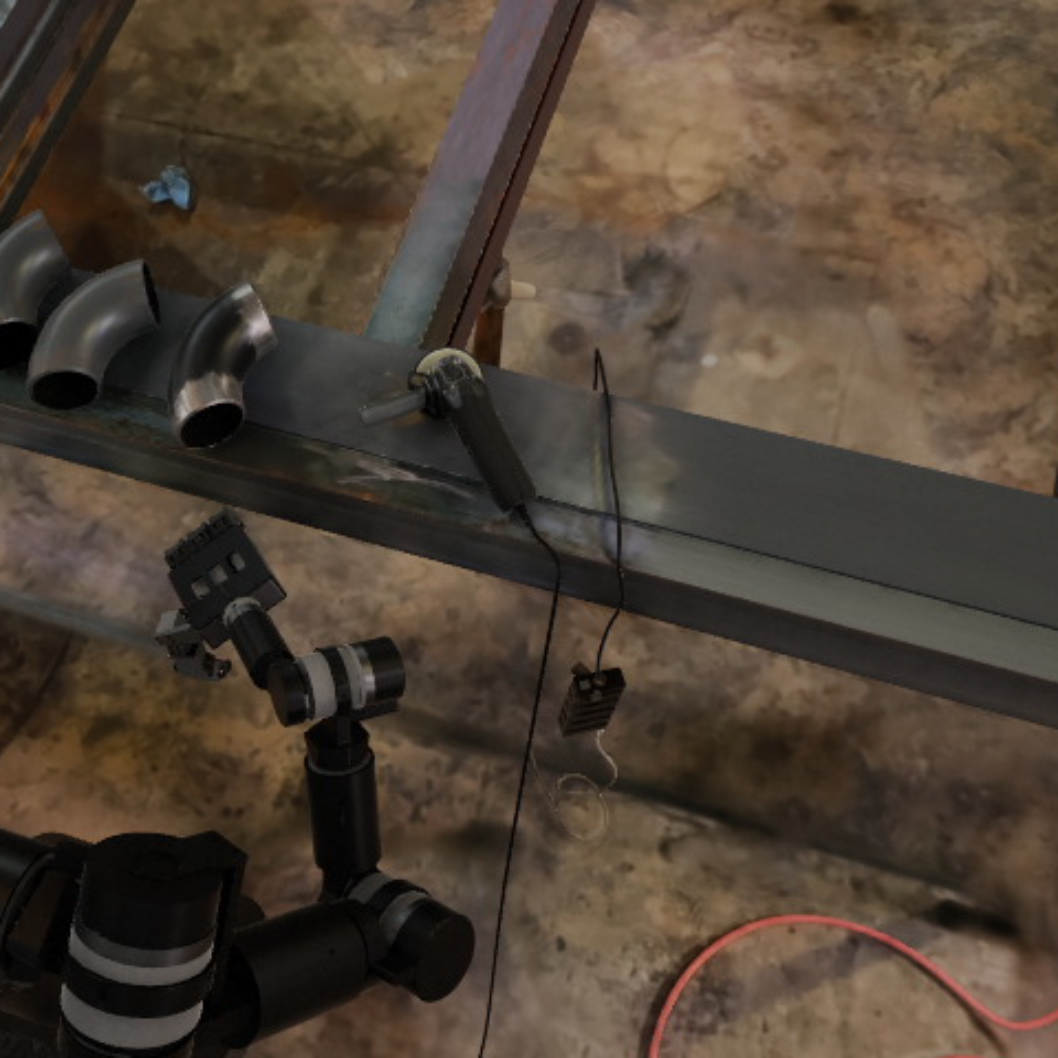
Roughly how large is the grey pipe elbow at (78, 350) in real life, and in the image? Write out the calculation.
True size ≈ 28.2 cm
Endpoints: (35, 400), (149, 269)
Apparent size = √((149 − 35)² + (400 − 269)²) = 174 px
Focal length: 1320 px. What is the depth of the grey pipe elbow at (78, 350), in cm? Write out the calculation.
Depth = focal length × true size ÷ apparent size = 1320 × 28.2 ÷ 174 = 213.9 cm
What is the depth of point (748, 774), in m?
2.909
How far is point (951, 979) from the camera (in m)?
2.667
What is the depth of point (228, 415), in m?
2.005
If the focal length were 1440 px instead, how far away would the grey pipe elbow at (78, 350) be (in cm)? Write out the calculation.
Depth = focal length × true size ÷ apparent size = 1440 × 28.2 ÷ 174 = 233.4 cm
